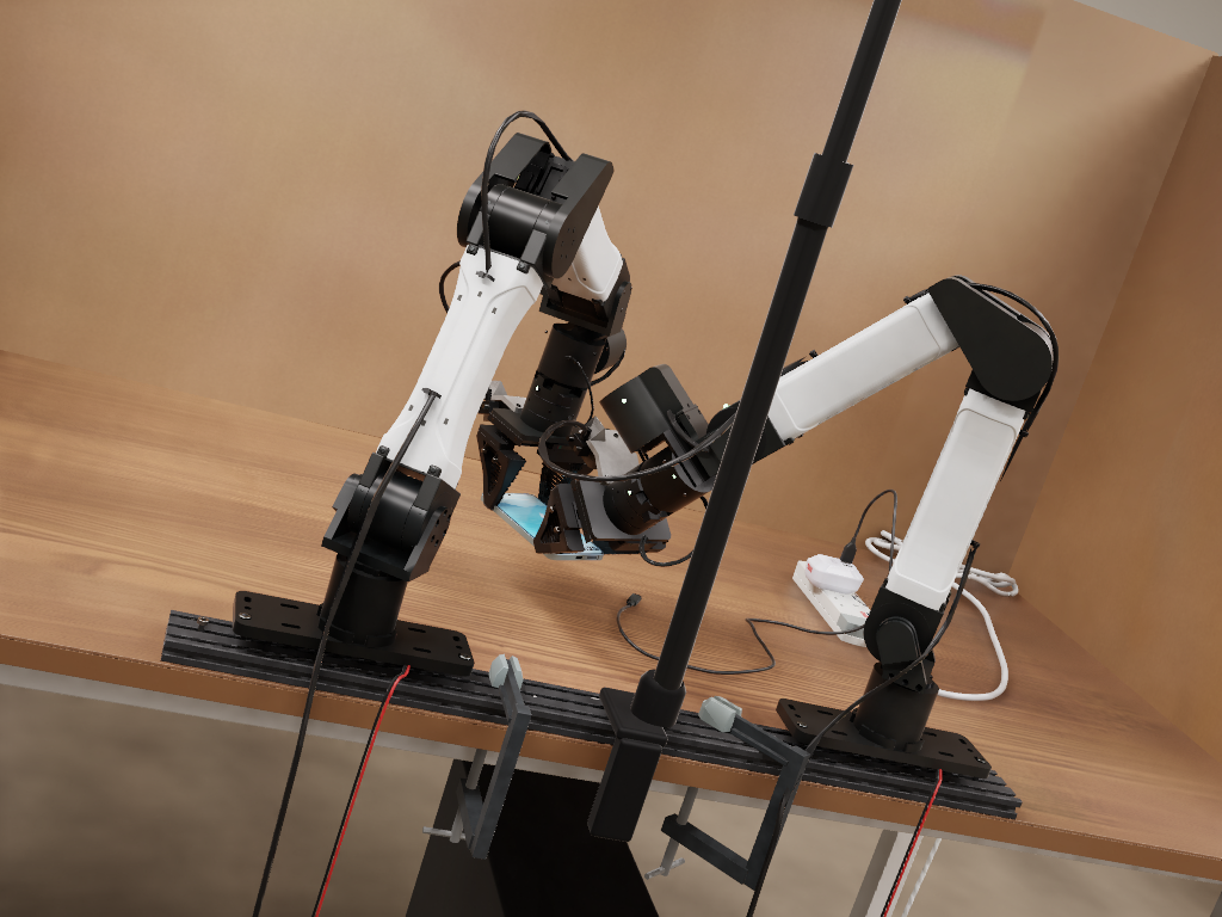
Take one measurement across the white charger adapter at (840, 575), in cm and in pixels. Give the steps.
Actual size ≈ 7.2 cm
Opposite edges: (805, 567), (862, 581)
Size in pixels = sqrt((862 - 805)^2 + (581 - 567)^2) = 59 px
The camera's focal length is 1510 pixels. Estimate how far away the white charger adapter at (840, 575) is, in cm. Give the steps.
Distance from the camera = focal length * actual size / size in pixels = 1510 * 7.2 / 59 = 184.3 cm
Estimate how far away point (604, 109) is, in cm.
193.1
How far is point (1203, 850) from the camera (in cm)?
149.4
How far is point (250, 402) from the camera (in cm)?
195.0
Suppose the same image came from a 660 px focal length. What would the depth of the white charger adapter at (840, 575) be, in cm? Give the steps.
Distance from the camera = focal length * actual size / size in pixels = 660 * 7.2 / 59 = 80.5 cm
